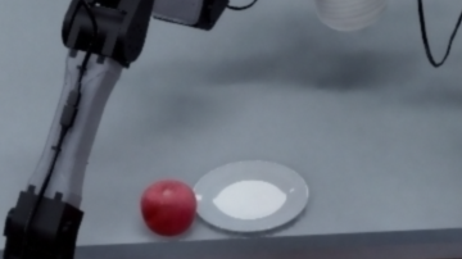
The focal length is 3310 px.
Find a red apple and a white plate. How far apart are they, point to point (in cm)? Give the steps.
Red apple: at (176, 212), depth ≈ 434.3 cm
White plate: at (281, 194), depth ≈ 442.5 cm
Gap in the image plane ≈ 14.8 cm
Depth gap = 442.5 − 434.3 = 8.2 cm
Total distance = √(gap in the image plane² + depth gap²) = √(14.8² + 8.2²) = 16.9 cm
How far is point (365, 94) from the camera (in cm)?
459.4
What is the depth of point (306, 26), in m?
4.740
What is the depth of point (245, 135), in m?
4.545
